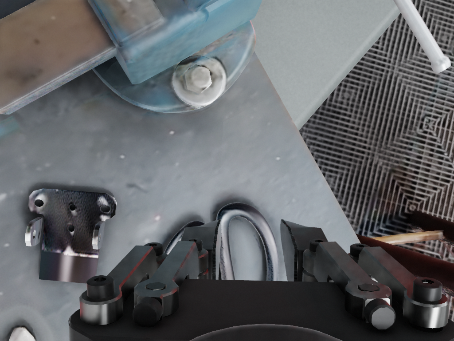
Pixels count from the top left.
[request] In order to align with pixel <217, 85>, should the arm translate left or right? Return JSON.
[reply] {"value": "left"}
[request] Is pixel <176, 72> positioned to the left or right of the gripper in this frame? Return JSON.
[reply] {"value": "left"}
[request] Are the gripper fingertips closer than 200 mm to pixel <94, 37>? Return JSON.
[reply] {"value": true}
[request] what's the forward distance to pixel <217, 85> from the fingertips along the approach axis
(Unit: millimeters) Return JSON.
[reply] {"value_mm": 83}
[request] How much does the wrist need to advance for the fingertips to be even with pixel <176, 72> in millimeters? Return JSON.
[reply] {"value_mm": 83}
